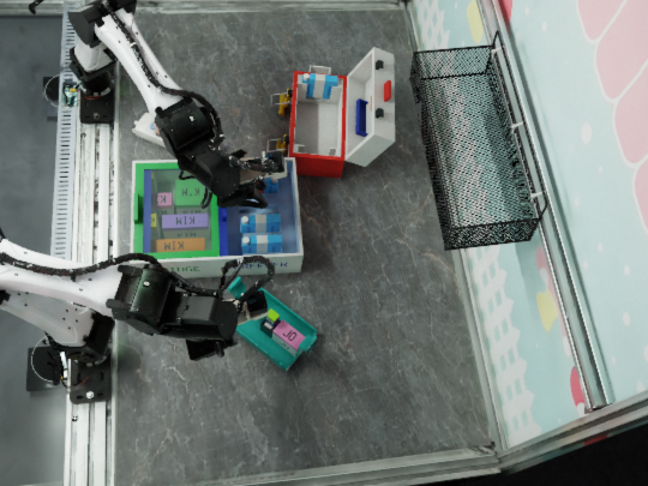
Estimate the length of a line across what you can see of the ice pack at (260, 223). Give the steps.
True size ≈ 8.0 cm
Opposite edges: (241, 223), (280, 223)
Size in the image = 280 − 241 = 39 px
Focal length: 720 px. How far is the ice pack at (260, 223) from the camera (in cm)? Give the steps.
Distance = focal length × true size ÷ size in the image = 720 × 8.0 ÷ 39 = 147.7 cm
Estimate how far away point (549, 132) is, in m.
1.204
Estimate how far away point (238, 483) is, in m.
1.310
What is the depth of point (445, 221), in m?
1.172
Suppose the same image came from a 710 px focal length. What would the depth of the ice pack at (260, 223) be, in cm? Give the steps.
Distance = focal length × true size ÷ size in the image = 710 × 8.0 ÷ 39 = 145.6 cm
